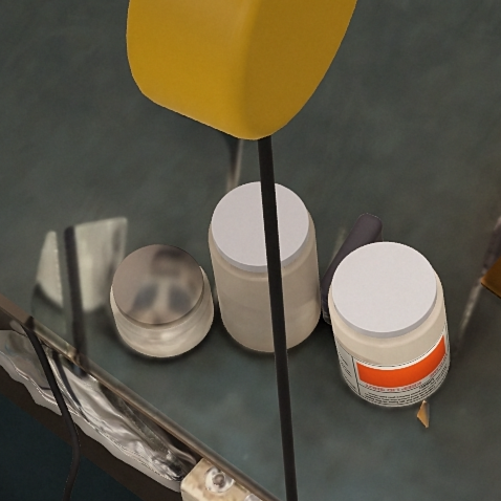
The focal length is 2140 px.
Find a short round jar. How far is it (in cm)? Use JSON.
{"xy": [143, 308], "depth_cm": 172.7}
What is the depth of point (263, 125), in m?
0.656
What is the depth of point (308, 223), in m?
1.664
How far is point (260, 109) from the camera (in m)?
0.648
